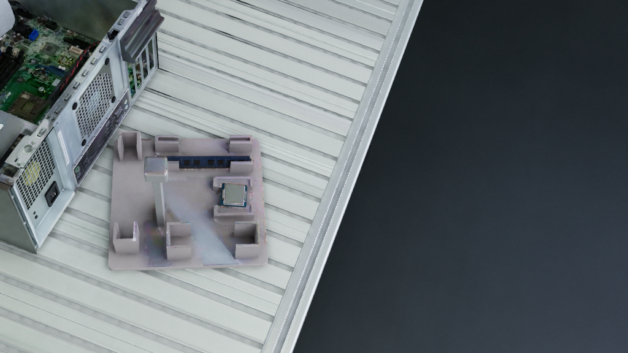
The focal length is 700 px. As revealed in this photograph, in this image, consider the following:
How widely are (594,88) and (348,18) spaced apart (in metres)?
1.41

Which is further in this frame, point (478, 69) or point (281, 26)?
point (478, 69)

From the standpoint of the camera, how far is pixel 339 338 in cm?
177.4

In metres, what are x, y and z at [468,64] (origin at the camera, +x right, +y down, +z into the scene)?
(0.513, -0.374, 2.322)

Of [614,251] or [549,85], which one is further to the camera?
[549,85]

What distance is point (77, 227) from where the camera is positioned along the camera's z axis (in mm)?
969

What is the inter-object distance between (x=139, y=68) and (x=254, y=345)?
1.560 feet

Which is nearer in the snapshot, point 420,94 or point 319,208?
point 319,208

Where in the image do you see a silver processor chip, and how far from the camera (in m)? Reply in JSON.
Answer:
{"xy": [233, 194], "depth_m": 1.006}

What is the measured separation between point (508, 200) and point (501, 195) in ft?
0.08

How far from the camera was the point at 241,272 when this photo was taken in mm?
970

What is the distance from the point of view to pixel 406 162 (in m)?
2.08

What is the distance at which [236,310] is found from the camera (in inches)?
37.04

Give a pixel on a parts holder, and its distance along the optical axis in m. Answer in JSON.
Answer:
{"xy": [200, 233], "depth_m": 0.984}

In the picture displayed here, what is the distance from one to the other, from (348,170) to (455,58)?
4.445 feet

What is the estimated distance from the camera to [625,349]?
1.87 metres

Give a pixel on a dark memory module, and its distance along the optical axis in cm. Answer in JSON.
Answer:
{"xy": [215, 159], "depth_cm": 102.2}

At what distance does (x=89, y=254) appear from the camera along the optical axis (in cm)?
95.1

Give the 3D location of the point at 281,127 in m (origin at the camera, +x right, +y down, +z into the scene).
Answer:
(-0.052, -0.078, 1.105)

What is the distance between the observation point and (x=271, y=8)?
4.044 feet
